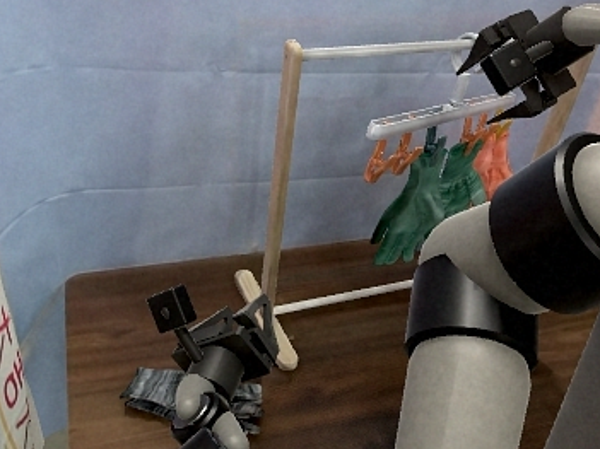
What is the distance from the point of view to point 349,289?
1.181 metres

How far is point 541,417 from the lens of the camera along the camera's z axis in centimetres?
97.8

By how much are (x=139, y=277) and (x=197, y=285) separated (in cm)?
9.9

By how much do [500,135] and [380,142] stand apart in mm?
336

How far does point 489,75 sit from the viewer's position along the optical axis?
2.306ft

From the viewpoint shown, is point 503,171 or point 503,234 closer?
point 503,234

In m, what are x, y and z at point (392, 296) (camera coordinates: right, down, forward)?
(0.155, 0.120, 1.174)

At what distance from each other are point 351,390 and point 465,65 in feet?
1.560

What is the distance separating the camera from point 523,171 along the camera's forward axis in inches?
16.52

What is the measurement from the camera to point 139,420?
0.932 metres

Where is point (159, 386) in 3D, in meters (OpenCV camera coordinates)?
(-0.186, 0.216, 0.937)

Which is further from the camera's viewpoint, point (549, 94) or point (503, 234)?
point (549, 94)

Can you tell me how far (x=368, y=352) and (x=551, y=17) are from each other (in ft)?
1.809

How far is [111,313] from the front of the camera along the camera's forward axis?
1098mm

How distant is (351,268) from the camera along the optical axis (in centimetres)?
122.7

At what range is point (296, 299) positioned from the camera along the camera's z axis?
115.1cm

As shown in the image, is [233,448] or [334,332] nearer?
[233,448]
